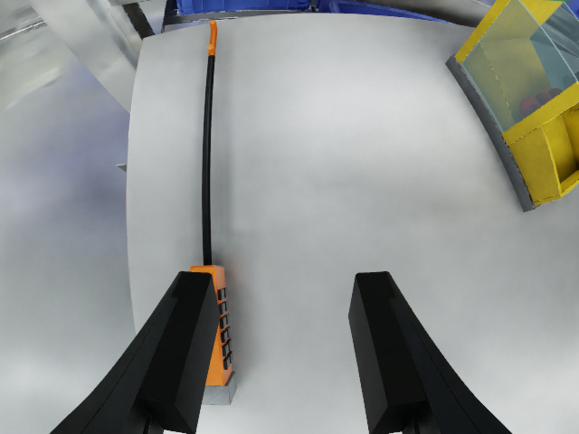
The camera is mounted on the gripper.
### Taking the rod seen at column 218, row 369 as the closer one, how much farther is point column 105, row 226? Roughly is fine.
83 cm

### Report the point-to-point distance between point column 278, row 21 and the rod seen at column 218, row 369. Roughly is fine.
25 cm

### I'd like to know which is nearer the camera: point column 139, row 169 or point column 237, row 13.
point column 139, row 169

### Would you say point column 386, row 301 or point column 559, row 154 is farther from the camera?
point column 559, row 154

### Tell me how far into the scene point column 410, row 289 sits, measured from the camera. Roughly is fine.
17 cm

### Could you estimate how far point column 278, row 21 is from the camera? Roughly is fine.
21 cm

